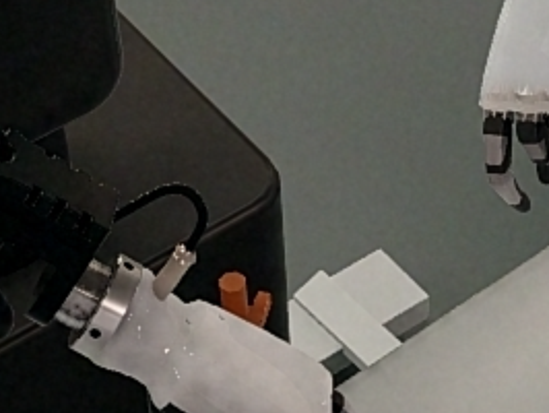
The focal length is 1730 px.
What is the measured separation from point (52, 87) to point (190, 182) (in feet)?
0.614

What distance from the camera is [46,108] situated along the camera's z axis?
1.098 m

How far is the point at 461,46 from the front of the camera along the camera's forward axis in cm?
257.5

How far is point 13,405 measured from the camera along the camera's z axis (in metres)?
1.197

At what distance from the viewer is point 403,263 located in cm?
229.8

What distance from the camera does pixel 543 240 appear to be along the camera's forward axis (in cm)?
231.3

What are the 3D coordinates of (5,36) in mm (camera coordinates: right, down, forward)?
(-162, -103, 1040)

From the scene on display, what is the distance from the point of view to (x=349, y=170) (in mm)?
2417

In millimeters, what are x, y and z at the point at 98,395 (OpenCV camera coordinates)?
(-128, 137, 1249)

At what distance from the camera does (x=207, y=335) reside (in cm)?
86.3

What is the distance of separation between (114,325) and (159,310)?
2.6cm

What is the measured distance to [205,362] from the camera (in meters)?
0.845

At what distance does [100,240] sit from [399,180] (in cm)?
159.8

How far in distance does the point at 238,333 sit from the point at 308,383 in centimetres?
4.4

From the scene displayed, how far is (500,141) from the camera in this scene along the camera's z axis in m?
0.992

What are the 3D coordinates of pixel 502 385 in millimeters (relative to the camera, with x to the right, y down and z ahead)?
(146, 114, 1111)
